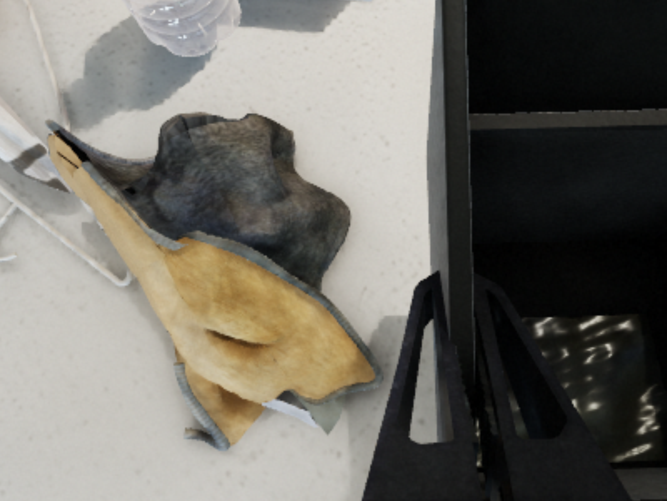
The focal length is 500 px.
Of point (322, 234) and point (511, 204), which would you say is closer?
point (511, 204)

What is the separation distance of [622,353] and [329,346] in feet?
0.466

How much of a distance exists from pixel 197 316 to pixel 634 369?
0.580 ft

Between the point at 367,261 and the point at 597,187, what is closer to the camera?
the point at 597,187

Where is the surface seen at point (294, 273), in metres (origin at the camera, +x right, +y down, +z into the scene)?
(-0.020, 0.012, 0.274)

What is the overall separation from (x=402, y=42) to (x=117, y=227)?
8.06 inches

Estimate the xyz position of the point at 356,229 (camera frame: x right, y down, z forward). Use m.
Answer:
(0.014, -0.012, 0.288)

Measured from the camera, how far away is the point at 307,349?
0.242 m

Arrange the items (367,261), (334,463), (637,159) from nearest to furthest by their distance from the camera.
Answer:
1. (637,159)
2. (334,463)
3. (367,261)

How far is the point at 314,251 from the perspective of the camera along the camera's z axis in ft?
0.885

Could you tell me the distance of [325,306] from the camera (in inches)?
9.97

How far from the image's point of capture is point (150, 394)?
277 millimetres

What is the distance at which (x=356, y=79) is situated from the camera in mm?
319

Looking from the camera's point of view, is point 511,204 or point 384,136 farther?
point 384,136

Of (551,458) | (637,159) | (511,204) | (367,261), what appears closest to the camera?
(551,458)

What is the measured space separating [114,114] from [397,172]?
178 millimetres

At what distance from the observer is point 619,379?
0.137 meters

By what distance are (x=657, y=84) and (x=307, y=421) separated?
0.213 meters

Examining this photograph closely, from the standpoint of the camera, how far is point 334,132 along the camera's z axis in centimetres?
30.9

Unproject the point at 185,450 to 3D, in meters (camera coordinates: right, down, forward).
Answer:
(-0.074, 0.103, 0.265)

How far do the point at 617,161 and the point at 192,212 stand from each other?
0.661 feet

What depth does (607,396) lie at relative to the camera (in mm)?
136

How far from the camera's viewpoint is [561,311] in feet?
0.495
